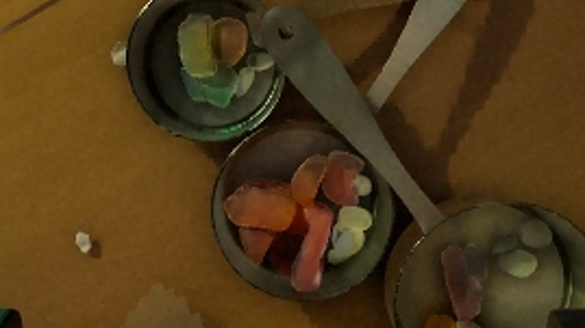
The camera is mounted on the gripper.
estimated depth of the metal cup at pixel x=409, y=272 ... 351 mm.
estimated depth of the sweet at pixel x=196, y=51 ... 323 mm.
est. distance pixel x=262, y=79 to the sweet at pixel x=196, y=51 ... 33 mm.
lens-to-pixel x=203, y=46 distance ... 323 mm.
